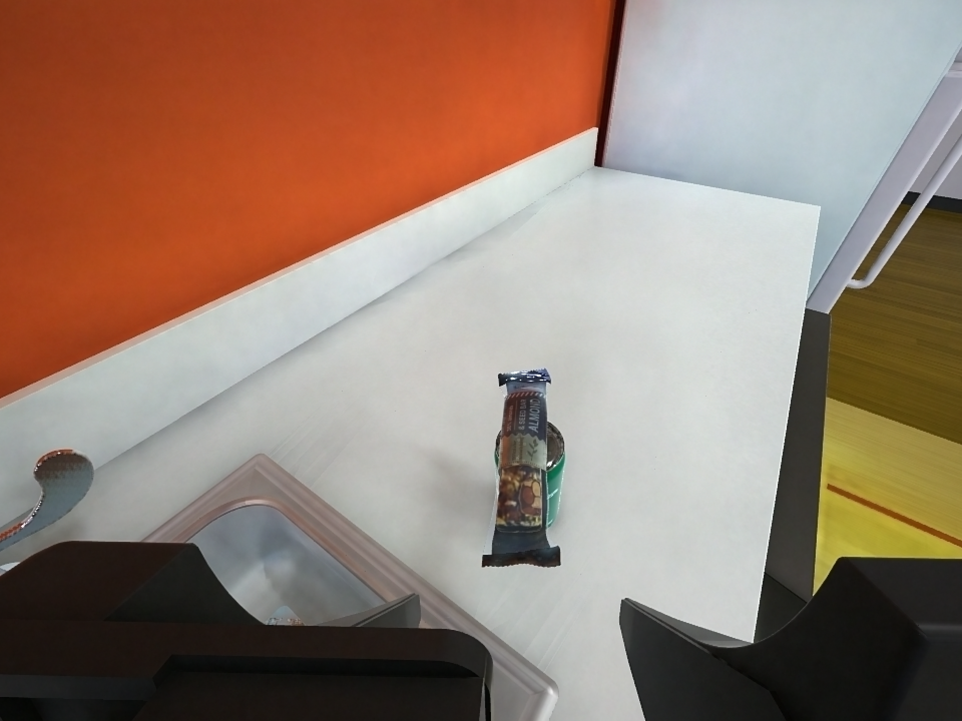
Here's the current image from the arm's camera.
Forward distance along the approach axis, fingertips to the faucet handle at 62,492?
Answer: approx. 139 millimeters
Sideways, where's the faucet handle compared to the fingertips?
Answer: left 358 millimeters
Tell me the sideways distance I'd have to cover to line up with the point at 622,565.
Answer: right 85 millimeters
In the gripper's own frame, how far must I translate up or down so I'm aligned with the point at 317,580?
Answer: down 225 millimeters
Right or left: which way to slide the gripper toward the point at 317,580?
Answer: left
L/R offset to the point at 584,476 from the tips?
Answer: right 62 millimeters
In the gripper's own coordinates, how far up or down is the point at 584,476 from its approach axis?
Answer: down 106 millimeters
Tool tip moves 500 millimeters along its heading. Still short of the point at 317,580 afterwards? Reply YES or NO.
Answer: NO
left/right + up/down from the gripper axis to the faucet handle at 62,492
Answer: left 358 millimeters and down 60 millimeters
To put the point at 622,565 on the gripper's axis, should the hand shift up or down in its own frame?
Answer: down
